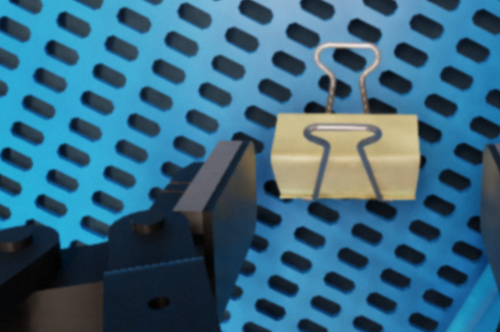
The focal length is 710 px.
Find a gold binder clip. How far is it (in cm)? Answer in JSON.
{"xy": [310, 165], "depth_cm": 15.3}
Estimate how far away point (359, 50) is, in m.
0.161
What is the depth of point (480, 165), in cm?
16.8
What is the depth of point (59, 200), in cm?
17.2
